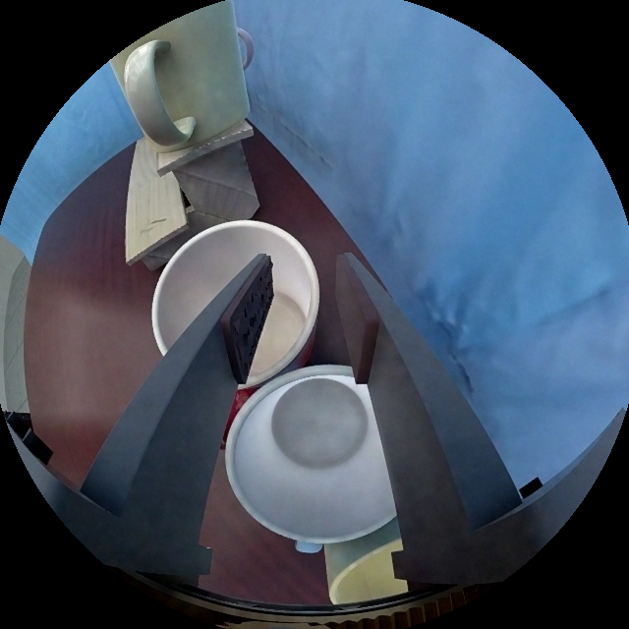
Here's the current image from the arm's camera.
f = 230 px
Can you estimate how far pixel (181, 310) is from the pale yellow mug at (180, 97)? Estimated: 0.126 m.
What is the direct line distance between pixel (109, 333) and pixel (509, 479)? About 0.298 m.
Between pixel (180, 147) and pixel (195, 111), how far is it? ~0.028 m
